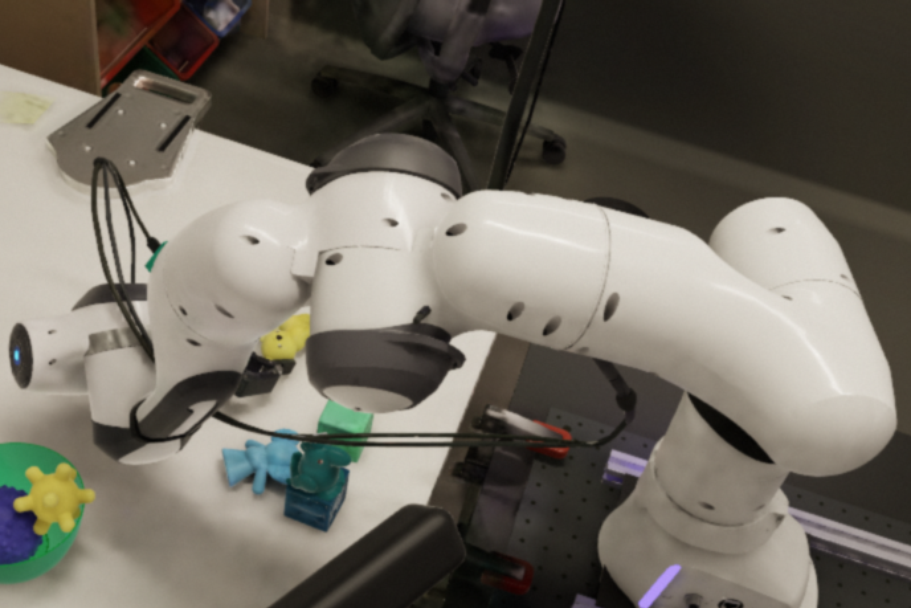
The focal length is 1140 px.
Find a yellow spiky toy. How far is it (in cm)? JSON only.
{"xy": [61, 504], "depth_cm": 113.3}
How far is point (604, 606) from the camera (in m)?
1.096
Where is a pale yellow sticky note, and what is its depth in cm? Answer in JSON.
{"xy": [8, 109], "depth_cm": 167.3}
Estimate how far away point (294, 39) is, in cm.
300.1
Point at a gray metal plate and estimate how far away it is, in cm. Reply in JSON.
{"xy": [156, 158], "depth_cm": 162.9}
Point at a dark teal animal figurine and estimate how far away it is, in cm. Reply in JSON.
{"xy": [327, 477], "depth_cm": 122.5}
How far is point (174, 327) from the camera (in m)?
0.941
